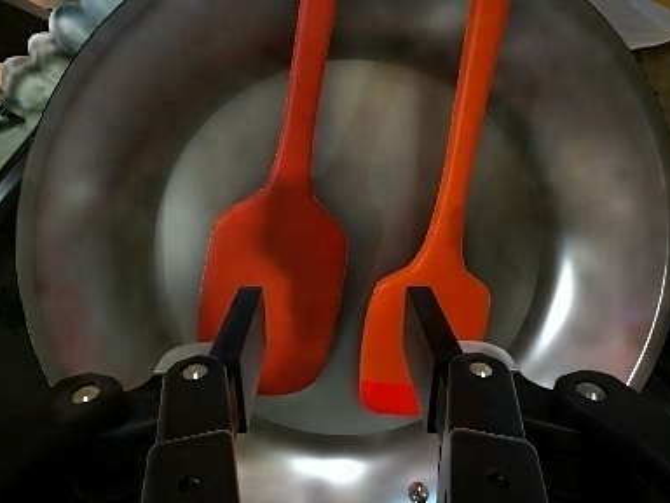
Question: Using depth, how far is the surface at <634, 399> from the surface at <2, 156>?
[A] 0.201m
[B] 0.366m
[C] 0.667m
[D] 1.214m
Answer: [B] 0.366m

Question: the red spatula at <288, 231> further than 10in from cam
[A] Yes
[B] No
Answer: [B] No

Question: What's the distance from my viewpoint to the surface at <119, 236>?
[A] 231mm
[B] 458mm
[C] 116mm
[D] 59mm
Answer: [A] 231mm

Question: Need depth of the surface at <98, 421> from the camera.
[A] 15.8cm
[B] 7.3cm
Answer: [B] 7.3cm

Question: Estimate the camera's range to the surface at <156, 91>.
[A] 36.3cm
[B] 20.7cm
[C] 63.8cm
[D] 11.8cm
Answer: [B] 20.7cm

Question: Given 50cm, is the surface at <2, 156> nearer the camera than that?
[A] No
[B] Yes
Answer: [B] Yes

